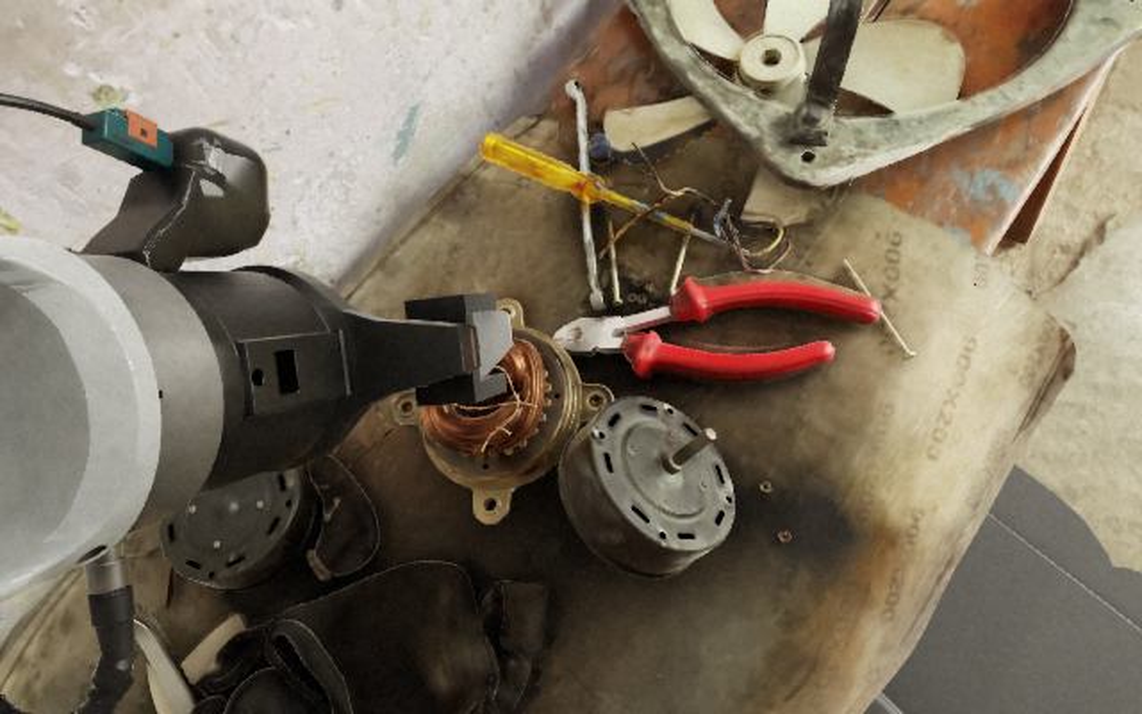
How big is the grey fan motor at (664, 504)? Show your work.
Physical size ≈ 8.7 cm
Opposite edges: (590, 420), (706, 551)
Apparent size = √((706 − 590)² + (551 − 420)²) = 175 px
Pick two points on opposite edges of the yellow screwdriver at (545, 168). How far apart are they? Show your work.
Physical size ≈ 12.5 cm
Opposite edges: (482, 142), (644, 210)
Apparent size = √((644 − 482)² + (210 − 142)²) = 176 px
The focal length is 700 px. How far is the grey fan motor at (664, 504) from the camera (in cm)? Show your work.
Depth = focal length × physical size / apparent size = 700 × 8.7 / 175 = 34.8 cm
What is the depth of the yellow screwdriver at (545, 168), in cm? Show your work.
Depth = focal length × physical size / apparent size = 700 × 12.5 / 176 = 49.7 cm
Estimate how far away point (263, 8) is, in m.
0.395
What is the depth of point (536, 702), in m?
0.393
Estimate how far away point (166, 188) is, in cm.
20.8
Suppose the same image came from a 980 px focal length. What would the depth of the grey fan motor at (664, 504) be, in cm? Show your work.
Depth = focal length × physical size / apparent size = 980 × 8.7 / 175 = 48.7 cm
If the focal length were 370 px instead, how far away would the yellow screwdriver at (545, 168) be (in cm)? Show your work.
Depth = focal length × physical size / apparent size = 370 × 12.5 / 176 = 26.3 cm
